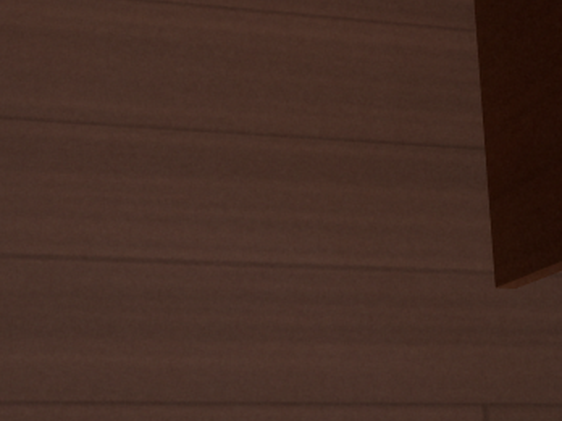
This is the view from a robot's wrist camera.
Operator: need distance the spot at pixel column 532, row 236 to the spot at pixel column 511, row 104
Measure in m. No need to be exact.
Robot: 0.13 meters
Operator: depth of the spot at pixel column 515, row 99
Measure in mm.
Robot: 1035 millimeters
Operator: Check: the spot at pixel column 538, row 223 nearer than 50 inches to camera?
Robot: yes
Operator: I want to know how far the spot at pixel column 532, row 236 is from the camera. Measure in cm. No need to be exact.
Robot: 99 centimeters
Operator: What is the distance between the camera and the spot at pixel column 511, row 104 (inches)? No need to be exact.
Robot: 41 inches
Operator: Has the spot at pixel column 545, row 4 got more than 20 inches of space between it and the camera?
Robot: yes
